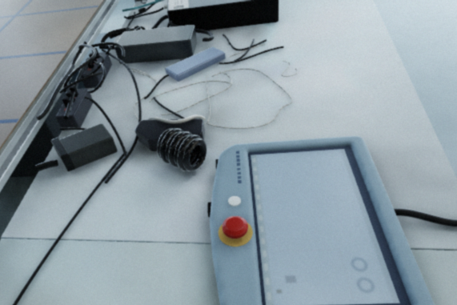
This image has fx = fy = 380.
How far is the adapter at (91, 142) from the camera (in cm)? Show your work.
Actual size: about 9.3 cm
Edge pixels: (59, 156), (111, 135)
Size in the image = sqrt((111 - 59)^2 + (156 - 135)^2) = 56 px
Distance = focal length * actual size / size in the image = 380 * 9.3 / 56 = 63.1 cm
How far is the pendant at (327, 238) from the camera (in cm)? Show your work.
Actual size: about 22.9 cm
Edge pixels: (211, 246), (404, 233)
Size in the image = sqrt((404 - 211)^2 + (246 - 233)^2) = 193 px
Distance = focal length * actual size / size in the image = 380 * 22.9 / 193 = 45.1 cm
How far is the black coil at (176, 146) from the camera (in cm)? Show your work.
Actual size: about 7.9 cm
Edge pixels: (159, 138), (204, 159)
Size in the image = sqrt((204 - 159)^2 + (159 - 138)^2) = 50 px
Distance = focal length * actual size / size in the image = 380 * 7.9 / 50 = 60.0 cm
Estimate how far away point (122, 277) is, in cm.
49.7
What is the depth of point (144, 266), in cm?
50.3
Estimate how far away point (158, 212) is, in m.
0.566
